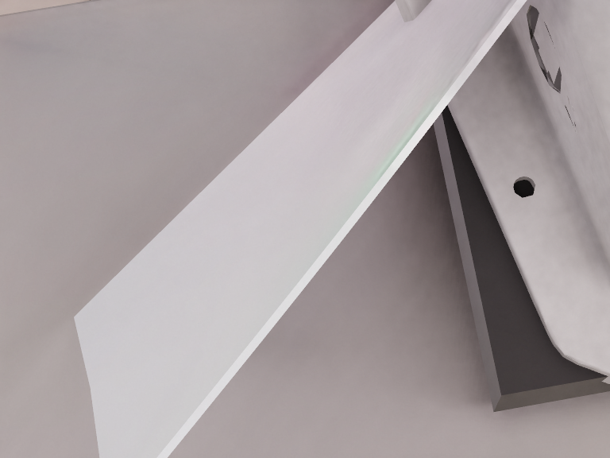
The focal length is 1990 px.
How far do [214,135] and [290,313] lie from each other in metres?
0.06

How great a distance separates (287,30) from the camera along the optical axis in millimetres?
595

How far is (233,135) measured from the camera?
1.923ft

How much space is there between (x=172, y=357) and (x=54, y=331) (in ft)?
0.30

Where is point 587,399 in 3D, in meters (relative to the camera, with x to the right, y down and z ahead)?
(0.080, 0.048, 0.564)

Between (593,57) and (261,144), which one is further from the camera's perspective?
(261,144)

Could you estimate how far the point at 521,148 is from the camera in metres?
0.54

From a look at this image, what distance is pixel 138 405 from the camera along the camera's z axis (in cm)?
48.1

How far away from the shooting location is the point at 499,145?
540 millimetres

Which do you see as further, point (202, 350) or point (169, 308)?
point (169, 308)

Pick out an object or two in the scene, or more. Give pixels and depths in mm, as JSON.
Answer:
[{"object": "light grey rectangular panel", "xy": [140, 337], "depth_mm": 517}]

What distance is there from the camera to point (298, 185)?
512 mm

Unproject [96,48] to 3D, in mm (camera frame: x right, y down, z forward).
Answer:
(-62, -54, 594)

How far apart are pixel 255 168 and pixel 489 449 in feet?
0.34

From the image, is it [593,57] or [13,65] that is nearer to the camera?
[593,57]

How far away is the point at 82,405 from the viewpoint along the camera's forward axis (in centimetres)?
56.4

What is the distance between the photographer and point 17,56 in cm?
59.3

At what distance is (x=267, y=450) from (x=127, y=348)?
0.06 meters
